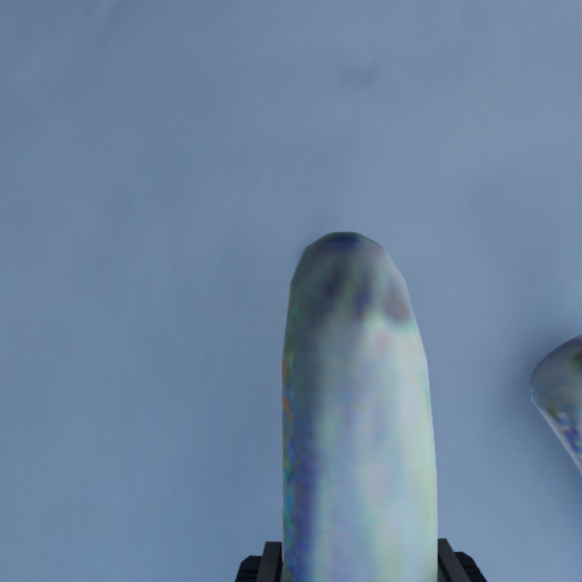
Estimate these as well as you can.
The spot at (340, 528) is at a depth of 119 mm.
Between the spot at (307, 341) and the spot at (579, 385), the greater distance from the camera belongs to the spot at (579, 385).
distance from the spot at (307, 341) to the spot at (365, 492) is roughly 39 mm
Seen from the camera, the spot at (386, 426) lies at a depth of 121 mm.
